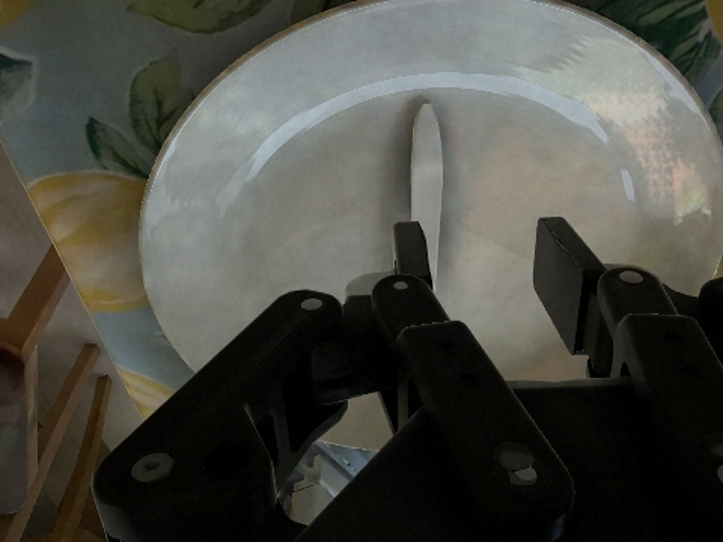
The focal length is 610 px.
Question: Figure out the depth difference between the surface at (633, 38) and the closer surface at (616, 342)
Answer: 6.7 centimeters.

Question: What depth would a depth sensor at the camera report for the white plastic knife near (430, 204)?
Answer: 22.5 centimeters.

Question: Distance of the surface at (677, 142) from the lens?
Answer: 20.3 centimeters.

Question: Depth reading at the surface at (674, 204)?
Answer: 22.4 centimeters.

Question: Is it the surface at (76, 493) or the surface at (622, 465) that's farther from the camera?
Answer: The surface at (76, 493).

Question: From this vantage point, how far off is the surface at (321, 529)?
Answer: 7.5 centimeters.

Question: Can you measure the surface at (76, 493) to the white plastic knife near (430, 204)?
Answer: 125.7 centimeters.

